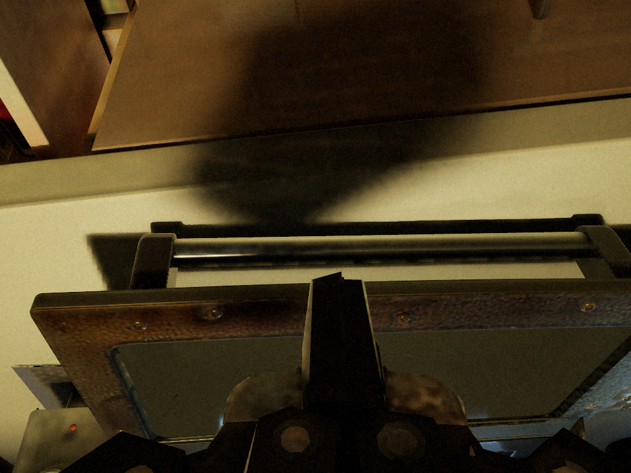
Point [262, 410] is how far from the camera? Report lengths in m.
0.073

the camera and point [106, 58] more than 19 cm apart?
Yes

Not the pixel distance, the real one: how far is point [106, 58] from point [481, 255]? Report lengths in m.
0.356

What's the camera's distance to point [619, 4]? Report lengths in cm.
36.7

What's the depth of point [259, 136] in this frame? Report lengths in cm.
30.1

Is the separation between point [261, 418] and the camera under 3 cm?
No

